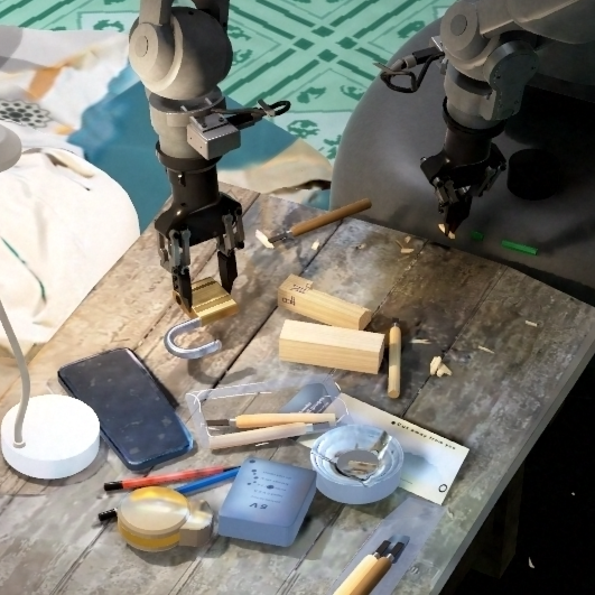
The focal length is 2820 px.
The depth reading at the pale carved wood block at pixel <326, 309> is 3.05 m.
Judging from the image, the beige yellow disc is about 0.09 m long.
